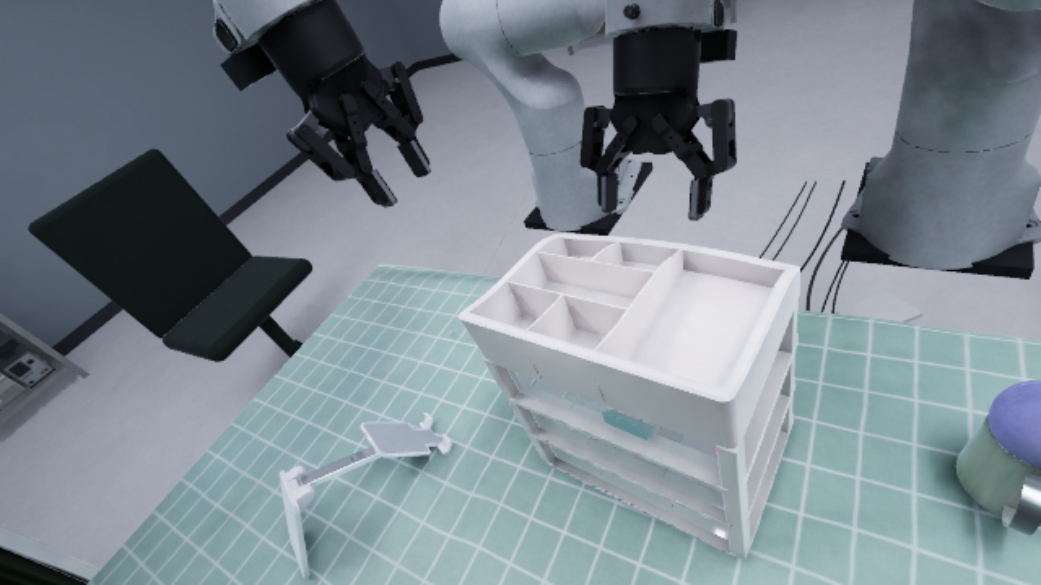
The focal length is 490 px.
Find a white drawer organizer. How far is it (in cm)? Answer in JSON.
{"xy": [631, 394], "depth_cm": 31.9}
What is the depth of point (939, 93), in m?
0.456
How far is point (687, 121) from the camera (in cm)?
42.3
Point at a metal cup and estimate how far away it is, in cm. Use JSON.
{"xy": [988, 476], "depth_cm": 37.3}
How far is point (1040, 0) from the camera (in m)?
0.337
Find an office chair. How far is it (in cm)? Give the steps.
Location: (132, 251)
Edges: (138, 321), (217, 214)
Size in pixels = √((217 - 138)² + (321 - 214)²) = 133 px
Physical size ≈ 43.0 cm
Depth = focal length · physical size / size in pixels = 490 · 43.0 / 133 = 158.4 cm
